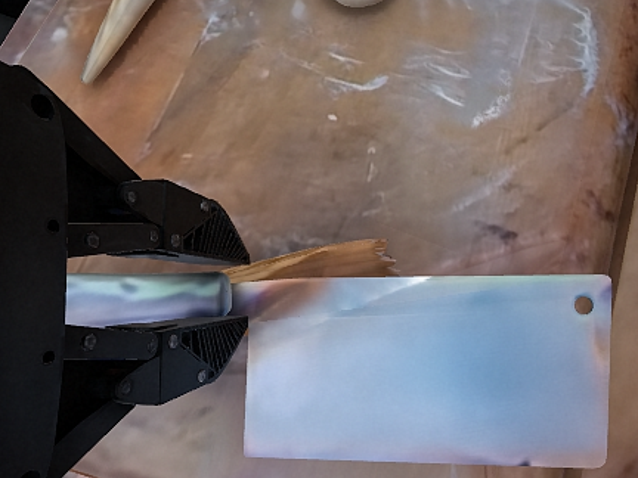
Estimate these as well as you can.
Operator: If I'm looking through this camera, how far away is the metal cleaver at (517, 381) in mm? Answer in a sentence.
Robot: From where the picture was taken, the metal cleaver at (517, 381) is about 170 millimetres away.
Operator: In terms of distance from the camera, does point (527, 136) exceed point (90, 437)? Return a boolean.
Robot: true
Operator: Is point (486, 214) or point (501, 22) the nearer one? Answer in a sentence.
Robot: Of point (486, 214) and point (501, 22), nearest the camera position is point (486, 214).
